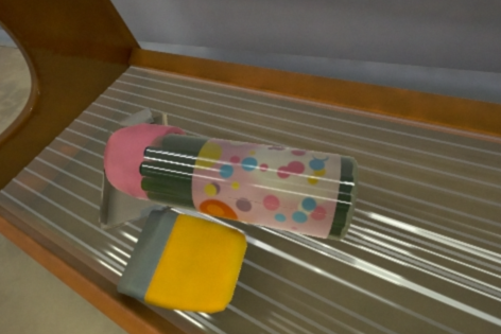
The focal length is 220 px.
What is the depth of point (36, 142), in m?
0.174
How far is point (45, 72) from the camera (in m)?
0.167
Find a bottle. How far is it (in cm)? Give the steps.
Position in the image: (234, 168)
Edge pixels: (142, 161), (356, 200)
Span in pixels = √((356 − 142)² + (200 − 161)²) = 218 px
Actual span ≈ 9.2 cm
Depth = focal length × actual span / span in pixels = 220 × 9.2 / 218 = 9.3 cm
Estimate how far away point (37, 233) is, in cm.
13.8
